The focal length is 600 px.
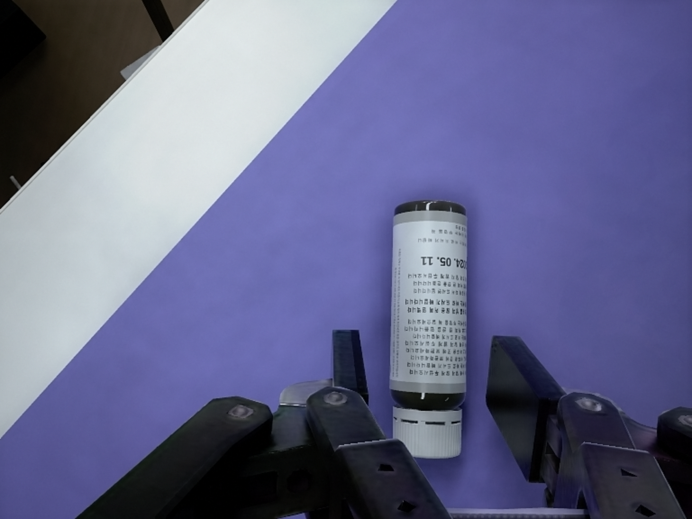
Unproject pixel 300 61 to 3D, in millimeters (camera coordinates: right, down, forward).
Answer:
(-17, -72, 217)

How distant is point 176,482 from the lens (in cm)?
9.2

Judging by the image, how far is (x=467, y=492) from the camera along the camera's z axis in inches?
7.76

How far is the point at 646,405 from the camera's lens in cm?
20.3

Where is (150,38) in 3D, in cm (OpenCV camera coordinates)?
(-32.4, -36.8, 99.1)

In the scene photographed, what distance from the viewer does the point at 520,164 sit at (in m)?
0.212

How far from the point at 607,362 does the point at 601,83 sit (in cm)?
10.0

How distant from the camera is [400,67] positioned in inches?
8.50

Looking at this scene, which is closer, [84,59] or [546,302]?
[546,302]

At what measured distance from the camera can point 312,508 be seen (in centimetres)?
11.8

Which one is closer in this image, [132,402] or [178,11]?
[132,402]

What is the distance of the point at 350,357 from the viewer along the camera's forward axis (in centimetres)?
14.5

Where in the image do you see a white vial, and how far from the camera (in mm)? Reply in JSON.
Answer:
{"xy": [416, 364], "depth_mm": 179}

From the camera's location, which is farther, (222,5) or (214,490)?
(222,5)

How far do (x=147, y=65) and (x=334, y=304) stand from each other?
109mm

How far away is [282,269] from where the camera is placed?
8.07 inches

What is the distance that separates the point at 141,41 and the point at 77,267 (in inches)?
35.43
